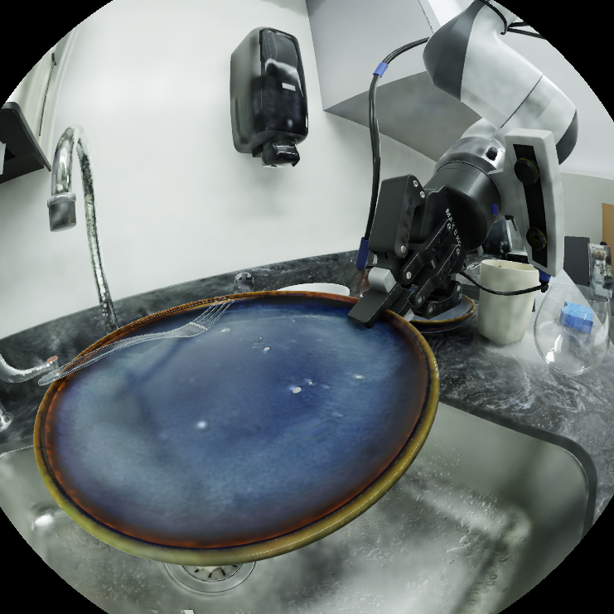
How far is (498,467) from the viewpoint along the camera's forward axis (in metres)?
0.17

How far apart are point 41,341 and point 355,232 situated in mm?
686

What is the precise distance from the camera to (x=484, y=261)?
30.3 cm

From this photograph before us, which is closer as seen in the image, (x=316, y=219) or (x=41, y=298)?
(x=41, y=298)

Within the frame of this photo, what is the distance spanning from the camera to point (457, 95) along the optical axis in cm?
15.7

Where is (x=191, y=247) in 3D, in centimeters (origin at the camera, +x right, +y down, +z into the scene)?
(-18.5, -9.6, 36.5)

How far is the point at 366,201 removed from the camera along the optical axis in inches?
24.10

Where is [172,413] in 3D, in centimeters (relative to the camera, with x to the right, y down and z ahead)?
(-6.2, 4.9, 9.7)

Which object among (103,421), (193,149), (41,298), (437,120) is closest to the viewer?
(103,421)

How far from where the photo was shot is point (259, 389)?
0.378 ft

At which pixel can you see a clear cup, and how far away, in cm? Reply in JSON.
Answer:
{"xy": [558, 326], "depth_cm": 17.4}

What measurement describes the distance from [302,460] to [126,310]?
1.164 ft

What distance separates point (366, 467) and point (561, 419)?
0.785 feet

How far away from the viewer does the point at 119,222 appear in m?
0.28

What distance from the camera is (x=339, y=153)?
20.56 inches

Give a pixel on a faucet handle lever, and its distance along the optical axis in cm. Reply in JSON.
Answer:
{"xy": [55, 361], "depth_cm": 19.1}

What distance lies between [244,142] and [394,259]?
0.35 m

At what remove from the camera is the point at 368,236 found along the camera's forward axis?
0.734 feet

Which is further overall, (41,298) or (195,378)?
(41,298)
